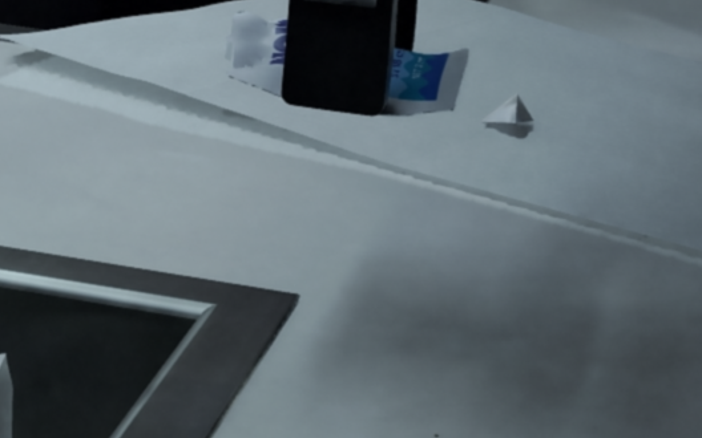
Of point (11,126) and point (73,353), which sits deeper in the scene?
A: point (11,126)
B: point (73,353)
A
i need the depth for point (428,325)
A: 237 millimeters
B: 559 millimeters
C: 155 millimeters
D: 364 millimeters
B
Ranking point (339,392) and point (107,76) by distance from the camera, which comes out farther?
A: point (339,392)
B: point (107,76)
B
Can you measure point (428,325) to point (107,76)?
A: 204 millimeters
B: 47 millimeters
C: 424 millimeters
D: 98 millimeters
A
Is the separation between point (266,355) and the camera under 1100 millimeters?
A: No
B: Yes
B
